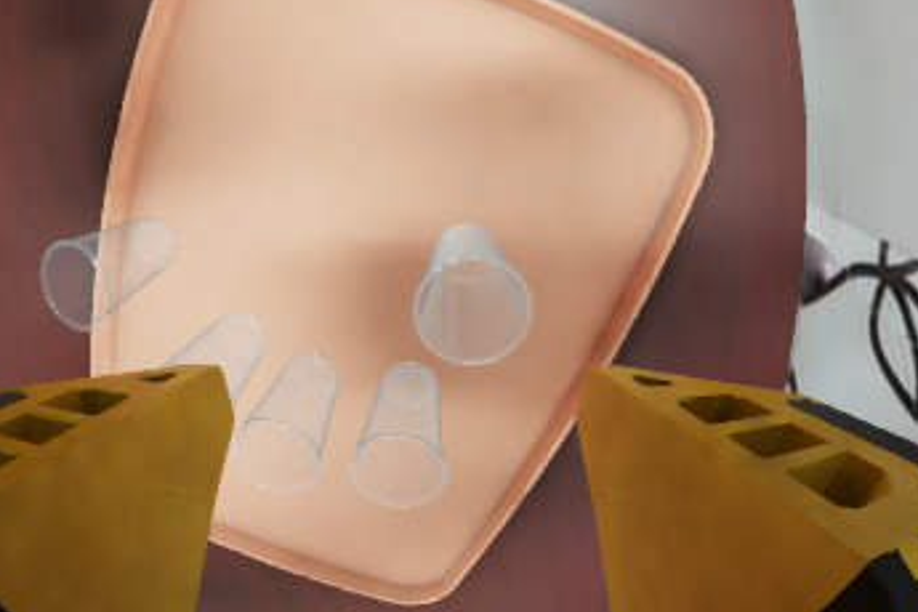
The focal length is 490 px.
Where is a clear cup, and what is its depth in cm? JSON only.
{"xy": [464, 264], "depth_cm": 18.0}
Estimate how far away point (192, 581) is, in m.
0.063
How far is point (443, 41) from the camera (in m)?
0.157
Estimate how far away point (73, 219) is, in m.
0.188
